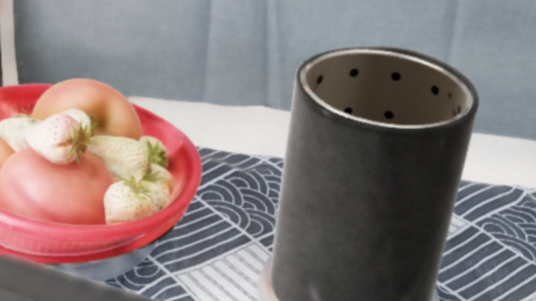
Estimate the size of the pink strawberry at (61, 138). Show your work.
Real size: about 3.4 cm
Edges: (39, 123), (84, 153)
Size in the image = sqrt((84 - 39)^2 + (153 - 123)^2) = 54 px
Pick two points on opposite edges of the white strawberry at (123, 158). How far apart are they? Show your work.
Real size: about 3.4 cm
Edges: (97, 158), (148, 158)
Size in the image = 148 - 97 = 51 px
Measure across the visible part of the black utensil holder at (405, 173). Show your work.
Real size: about 10.4 cm
Edges: (282, 171), (454, 202)
Size in the image = sqrt((454 - 282)^2 + (202 - 171)^2) = 175 px
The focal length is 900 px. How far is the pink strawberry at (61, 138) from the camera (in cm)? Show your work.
Distance = focal length * real size / size in the image = 900 * 3.4 / 54 = 56.7 cm
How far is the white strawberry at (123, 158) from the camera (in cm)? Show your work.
Distance = focal length * real size / size in the image = 900 * 3.4 / 51 = 60.0 cm
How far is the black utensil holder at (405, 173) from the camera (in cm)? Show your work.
Distance = focal length * real size / size in the image = 900 * 10.4 / 175 = 53.5 cm
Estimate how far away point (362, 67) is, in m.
0.58
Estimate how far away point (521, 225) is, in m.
0.70
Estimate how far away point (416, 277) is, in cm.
54.0
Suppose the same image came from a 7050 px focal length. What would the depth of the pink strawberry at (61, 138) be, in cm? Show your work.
Distance = focal length * real size / size in the image = 7050 * 3.4 / 54 = 443.9 cm
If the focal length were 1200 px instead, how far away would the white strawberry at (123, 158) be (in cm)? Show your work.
Distance = focal length * real size / size in the image = 1200 * 3.4 / 51 = 80.0 cm
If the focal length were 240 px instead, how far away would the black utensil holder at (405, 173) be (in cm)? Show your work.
Distance = focal length * real size / size in the image = 240 * 10.4 / 175 = 14.3 cm
